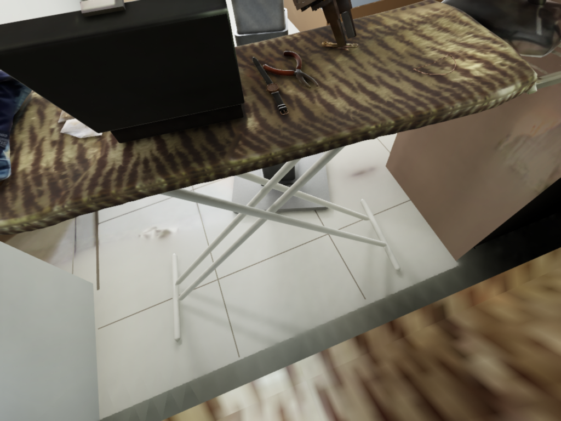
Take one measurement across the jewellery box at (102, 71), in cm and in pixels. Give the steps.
Physical size: about 20.9 cm
Endpoints: (25, 85), (235, 48)
Apparent size = sqrt((235 - 25)^2 + (85 - 48)^2) = 213 px
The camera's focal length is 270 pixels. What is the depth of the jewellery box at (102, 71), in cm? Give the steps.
Distance from the camera = focal length * physical size / apparent size = 270 * 20.9 / 213 = 26.5 cm
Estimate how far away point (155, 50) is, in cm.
25.9
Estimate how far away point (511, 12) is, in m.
0.494
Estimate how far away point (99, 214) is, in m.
1.399
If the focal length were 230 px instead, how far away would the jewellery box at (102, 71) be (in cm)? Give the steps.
Distance from the camera = focal length * physical size / apparent size = 230 * 20.9 / 213 = 22.6 cm
